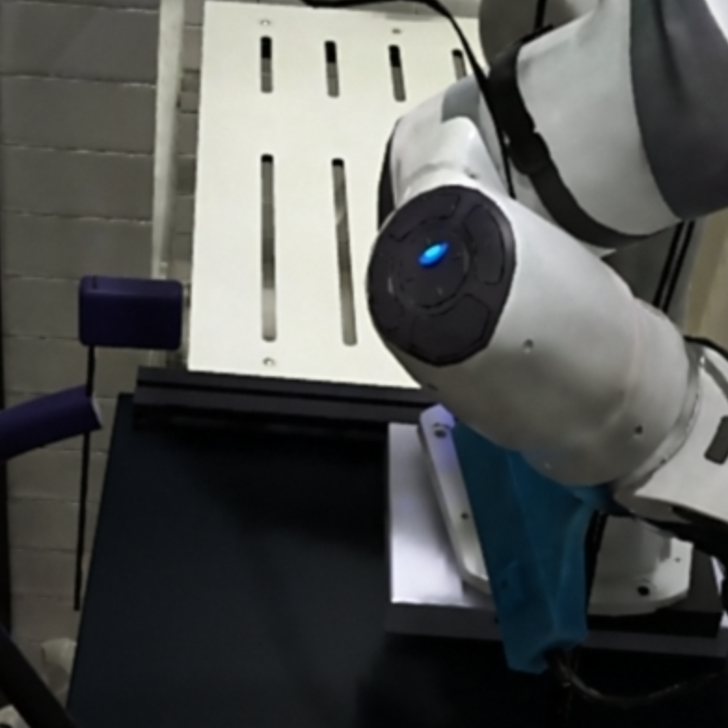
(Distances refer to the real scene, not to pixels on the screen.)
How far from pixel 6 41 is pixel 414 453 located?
0.644 metres

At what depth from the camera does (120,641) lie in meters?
1.084

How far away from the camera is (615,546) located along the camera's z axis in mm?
1083

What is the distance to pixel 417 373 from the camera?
71.6cm

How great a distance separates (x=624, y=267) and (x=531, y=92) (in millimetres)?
309

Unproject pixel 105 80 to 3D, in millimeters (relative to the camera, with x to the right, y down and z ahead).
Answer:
(-234, -255, 1648)

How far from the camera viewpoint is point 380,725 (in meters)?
1.055

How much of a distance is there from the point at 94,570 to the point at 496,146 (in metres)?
0.482

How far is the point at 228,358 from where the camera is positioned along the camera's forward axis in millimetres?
1976

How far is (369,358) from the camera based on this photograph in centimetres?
200.2

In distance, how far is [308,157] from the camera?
7.568ft

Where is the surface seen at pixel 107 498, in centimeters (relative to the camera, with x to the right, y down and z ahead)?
(-16.6, 8.7, 118.0)

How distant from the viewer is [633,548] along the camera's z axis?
108.7 centimetres

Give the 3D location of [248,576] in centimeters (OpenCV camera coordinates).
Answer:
(-7.2, 13.2, 113.8)

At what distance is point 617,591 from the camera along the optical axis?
1.091m
